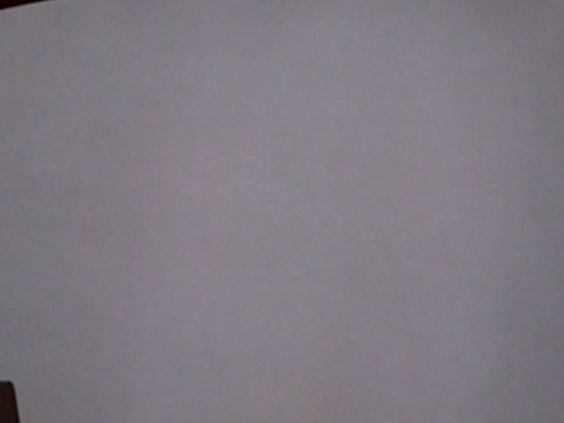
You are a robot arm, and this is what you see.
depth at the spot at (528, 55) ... 0.343 m.
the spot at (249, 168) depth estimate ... 0.334 m.
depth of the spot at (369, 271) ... 0.318 m.
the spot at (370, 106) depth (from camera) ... 0.339 m.
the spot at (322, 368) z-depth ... 0.307 m.
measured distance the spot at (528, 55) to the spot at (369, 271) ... 0.090 m.
